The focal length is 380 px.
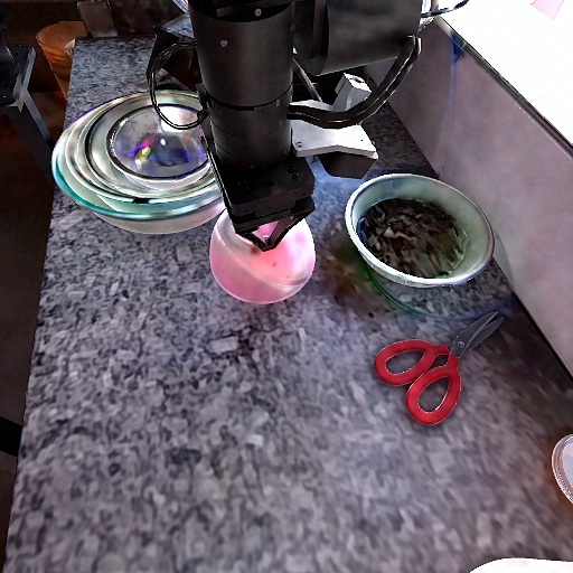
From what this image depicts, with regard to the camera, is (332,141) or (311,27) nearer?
(311,27)

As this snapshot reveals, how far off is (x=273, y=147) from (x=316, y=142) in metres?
0.037

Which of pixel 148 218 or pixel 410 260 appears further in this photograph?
pixel 410 260

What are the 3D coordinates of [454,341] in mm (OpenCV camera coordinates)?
(197, 65, 443)

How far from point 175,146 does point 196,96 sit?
0.080 m

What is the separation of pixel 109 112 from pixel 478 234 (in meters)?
0.521

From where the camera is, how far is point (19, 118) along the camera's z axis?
2.453 feet

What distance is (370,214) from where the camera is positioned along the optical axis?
52.0 centimetres

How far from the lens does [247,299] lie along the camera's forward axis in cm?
40.8

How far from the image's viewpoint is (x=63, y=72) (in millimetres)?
1425

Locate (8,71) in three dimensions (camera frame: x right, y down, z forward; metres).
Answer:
(-0.497, -0.385, 0.676)

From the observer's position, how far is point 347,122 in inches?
9.04

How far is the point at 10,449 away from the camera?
506 millimetres

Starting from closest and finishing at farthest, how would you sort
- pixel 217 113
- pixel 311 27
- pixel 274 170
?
pixel 311 27 → pixel 217 113 → pixel 274 170

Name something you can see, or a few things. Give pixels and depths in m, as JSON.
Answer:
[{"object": "green bowl", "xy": [432, 193], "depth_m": 0.536}, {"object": "red handled scissors", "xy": [465, 337], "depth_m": 0.447}]

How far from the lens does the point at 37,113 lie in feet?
2.552

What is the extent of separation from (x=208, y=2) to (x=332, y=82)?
40.5 cm

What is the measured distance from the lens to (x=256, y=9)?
18.1cm
